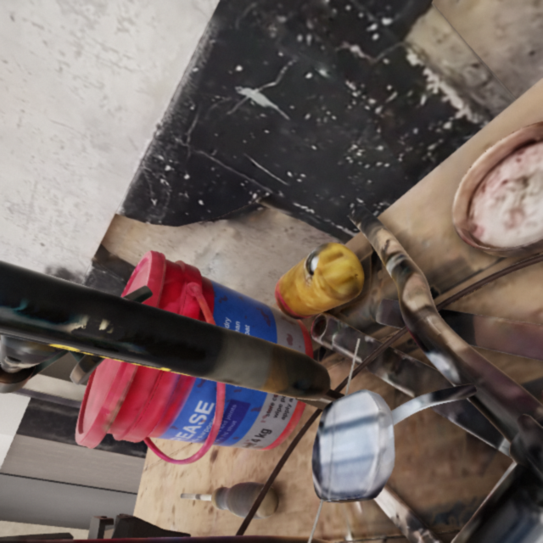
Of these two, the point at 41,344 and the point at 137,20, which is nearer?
the point at 41,344

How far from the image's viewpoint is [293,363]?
24.1 cm

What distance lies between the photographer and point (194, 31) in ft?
1.171

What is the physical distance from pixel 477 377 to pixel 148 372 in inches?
10.13

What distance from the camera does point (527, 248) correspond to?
0.258 metres

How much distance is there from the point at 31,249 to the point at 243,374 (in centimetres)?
53.7

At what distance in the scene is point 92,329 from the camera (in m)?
0.180

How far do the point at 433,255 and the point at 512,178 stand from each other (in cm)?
8.4

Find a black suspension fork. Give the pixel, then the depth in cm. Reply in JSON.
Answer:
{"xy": [170, 341], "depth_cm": 19.9}

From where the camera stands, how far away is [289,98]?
402 millimetres

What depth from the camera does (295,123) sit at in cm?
42.3

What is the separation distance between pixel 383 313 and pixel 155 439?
0.658m

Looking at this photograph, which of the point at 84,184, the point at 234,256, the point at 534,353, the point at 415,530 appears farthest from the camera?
the point at 234,256

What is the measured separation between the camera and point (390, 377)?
32.0cm

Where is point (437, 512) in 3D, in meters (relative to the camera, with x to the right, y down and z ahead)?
(0.111, 0.161, 0.257)

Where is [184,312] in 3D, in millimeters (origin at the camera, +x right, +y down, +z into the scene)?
(-81, 39, 360)

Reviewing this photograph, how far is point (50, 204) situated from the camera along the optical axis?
530mm

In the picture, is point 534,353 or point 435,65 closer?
point 534,353
